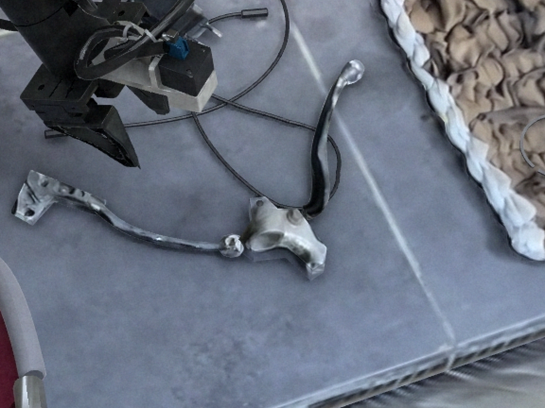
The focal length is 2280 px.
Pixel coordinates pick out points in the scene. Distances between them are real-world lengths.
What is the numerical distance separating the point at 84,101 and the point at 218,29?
0.973ft

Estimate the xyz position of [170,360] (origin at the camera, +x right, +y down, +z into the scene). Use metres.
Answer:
(-0.078, 0.120, 1.745)

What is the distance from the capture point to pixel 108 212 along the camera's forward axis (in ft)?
5.913

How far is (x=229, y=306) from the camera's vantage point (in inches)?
69.82

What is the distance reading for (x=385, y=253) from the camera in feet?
5.923

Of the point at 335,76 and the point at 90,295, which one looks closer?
the point at 90,295

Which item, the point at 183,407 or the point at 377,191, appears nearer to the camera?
the point at 183,407

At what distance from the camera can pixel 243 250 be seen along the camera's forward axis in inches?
70.61

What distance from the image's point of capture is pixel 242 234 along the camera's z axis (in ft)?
5.866

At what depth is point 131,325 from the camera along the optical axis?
5.777ft

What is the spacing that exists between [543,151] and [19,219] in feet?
1.394

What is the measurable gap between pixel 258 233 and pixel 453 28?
10.41 inches

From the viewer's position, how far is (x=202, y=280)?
70.30 inches

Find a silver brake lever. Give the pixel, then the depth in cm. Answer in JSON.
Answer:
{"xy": [285, 230], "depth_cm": 179.1}

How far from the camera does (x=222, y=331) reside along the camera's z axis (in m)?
1.761

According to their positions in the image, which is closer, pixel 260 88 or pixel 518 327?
pixel 518 327

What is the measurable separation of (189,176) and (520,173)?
0.266m

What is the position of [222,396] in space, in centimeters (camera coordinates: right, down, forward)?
(-3.8, 14.6, 173.0)
